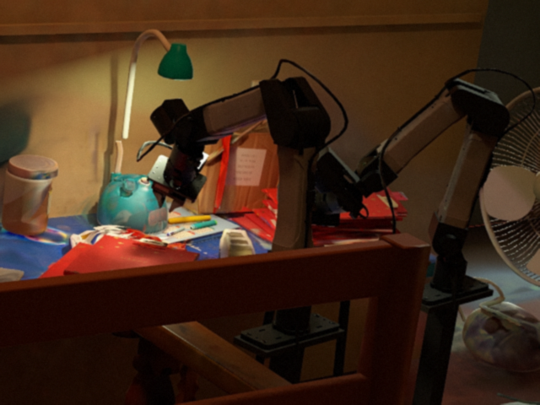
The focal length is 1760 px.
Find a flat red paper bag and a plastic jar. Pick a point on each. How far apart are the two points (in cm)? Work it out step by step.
Flat red paper bag: at (252, 227), depth ≈ 374.0 cm
Plastic jar: at (24, 215), depth ≈ 347.6 cm
Difference in the image plane ≈ 44.9 cm
Depth difference = 374.0 − 347.6 = 26.4 cm
Total distance = √(difference in the image plane² + depth difference²) = √(44.9² + 26.4²) = 52.1 cm
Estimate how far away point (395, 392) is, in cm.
261.2
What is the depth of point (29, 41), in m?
3.460
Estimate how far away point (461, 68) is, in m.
4.273
